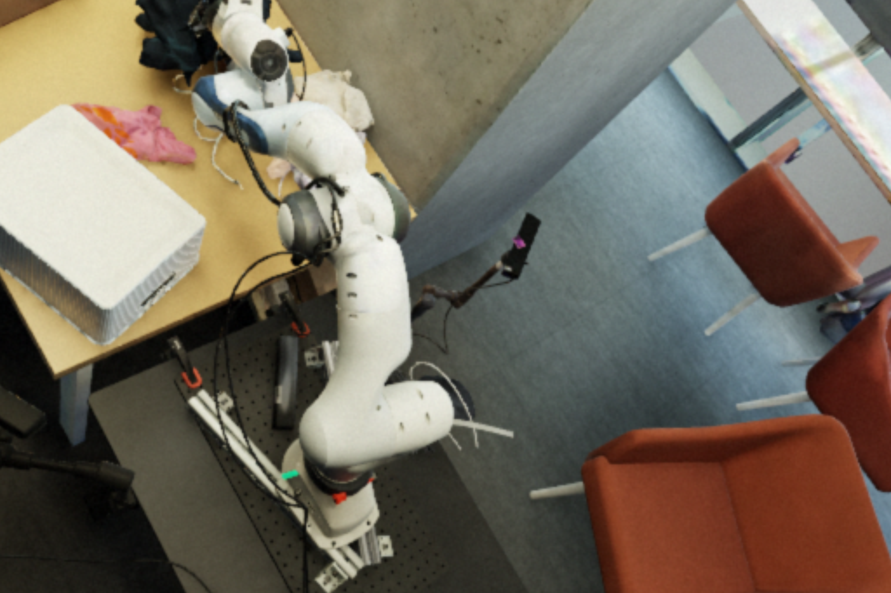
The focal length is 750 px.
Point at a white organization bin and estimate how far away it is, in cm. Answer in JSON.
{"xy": [110, 218], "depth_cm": 140.4}
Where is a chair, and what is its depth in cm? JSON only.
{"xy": [665, 489], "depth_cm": 221.6}
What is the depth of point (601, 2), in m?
1.326
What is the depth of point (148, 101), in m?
1.712
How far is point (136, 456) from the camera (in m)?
1.394
